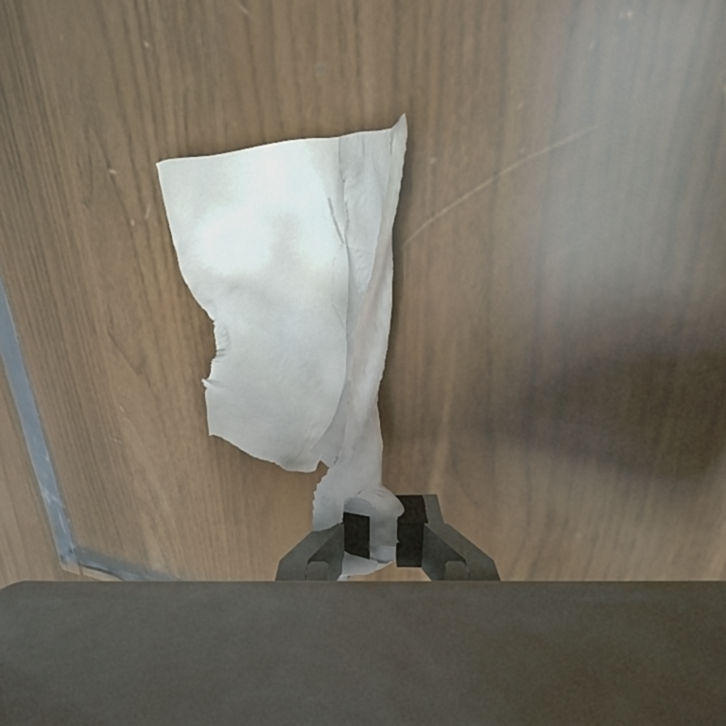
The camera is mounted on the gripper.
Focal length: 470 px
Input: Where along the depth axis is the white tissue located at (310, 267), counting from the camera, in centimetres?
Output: Around 18.8 centimetres
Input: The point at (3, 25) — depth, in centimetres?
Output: Around 20.1 centimetres
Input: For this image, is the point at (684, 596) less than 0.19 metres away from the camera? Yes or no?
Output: Yes
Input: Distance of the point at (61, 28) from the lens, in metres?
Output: Around 0.192 metres
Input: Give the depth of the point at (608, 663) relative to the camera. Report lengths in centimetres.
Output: Around 9.5 centimetres
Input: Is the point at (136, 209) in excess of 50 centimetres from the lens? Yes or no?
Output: No
